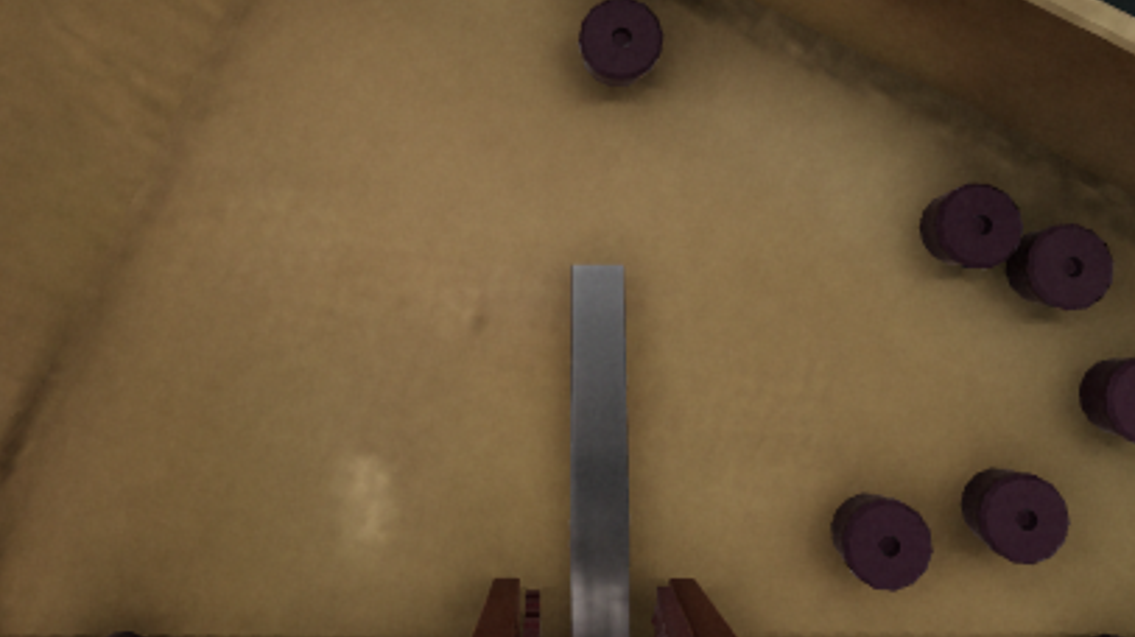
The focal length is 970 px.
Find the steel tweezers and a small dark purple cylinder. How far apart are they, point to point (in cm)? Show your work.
Steel tweezers: at (602, 507), depth: about 14.8 cm
Small dark purple cylinder: at (1032, 535), depth: about 14.1 cm
Offset across the image: about 6.2 cm
Depth offset = 14.8 - 14.1 = 0.7 cm
Total distance = sqrt(offset across the image^2 + depth offset^2) = sqrt(6.2^2 + 0.7^2) = 6.2 cm
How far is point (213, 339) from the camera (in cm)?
15.5
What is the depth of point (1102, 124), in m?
0.137
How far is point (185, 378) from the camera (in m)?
0.154
